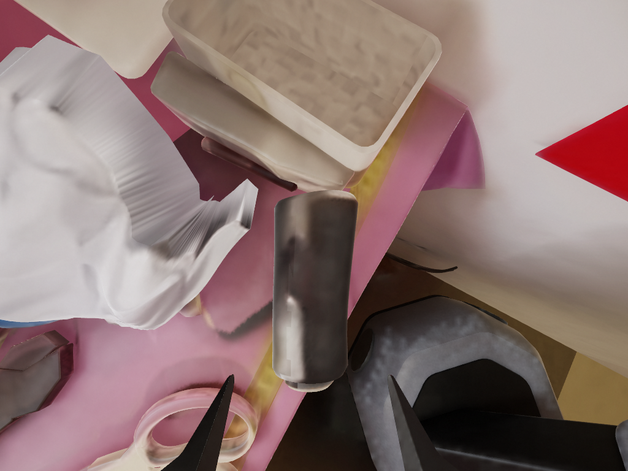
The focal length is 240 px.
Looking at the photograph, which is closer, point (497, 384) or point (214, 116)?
point (214, 116)

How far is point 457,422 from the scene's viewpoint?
1.801 feet

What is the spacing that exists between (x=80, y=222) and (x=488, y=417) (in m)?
0.773

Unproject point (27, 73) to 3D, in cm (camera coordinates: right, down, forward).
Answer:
(-10.4, -5.9, 8.7)

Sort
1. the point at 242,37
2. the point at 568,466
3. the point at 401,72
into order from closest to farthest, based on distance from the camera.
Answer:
the point at 401,72 → the point at 242,37 → the point at 568,466

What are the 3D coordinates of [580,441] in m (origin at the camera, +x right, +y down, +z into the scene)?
(0.477, 0.370, 0.431)

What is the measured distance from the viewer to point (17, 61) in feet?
0.293

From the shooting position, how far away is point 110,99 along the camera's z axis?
0.107 metres

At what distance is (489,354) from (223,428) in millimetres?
734

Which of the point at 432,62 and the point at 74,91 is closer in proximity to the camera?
the point at 74,91

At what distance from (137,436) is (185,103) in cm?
20.1

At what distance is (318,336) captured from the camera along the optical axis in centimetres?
12.5

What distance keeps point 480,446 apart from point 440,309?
320 millimetres

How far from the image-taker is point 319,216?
4.94 inches

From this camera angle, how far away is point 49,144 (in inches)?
3.33

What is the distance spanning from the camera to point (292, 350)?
0.126 meters

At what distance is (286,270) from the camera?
13.2cm
